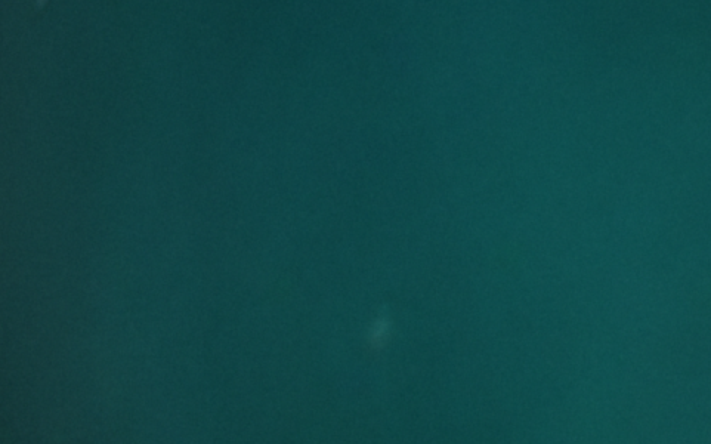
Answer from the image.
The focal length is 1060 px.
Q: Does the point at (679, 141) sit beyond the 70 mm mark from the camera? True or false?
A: true
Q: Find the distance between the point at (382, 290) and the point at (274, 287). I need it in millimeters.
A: 44 mm
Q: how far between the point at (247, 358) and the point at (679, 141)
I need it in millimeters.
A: 153 mm
